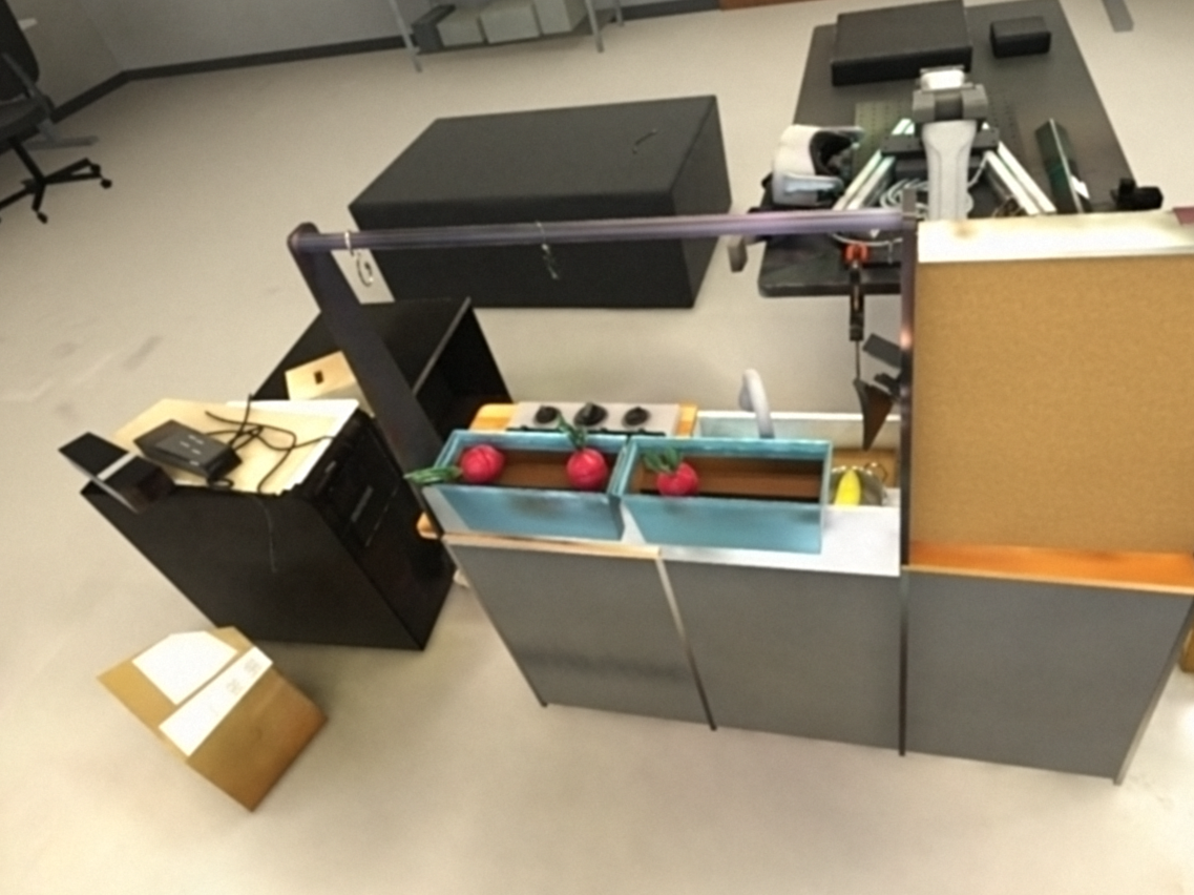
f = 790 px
Q: How long is the parcel near (248, 720) at its longest point, in m? Digits only.
A: 0.37
Q: Tell me how far into the scene the parcel near (248, 720) sits, measured from the camera. I need it in m. Digits only.
A: 1.49
